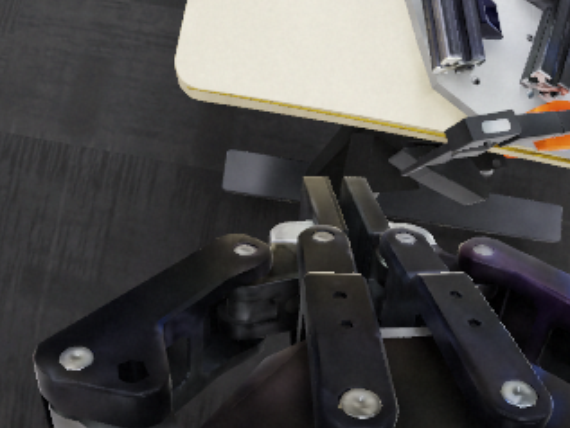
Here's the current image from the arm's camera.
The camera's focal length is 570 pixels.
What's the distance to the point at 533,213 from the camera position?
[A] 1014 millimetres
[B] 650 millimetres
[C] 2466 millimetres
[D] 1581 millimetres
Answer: A
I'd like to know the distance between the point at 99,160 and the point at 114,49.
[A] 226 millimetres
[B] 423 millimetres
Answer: A
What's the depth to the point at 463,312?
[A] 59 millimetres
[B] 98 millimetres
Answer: B
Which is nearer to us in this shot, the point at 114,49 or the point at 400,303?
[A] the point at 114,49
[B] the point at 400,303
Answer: B
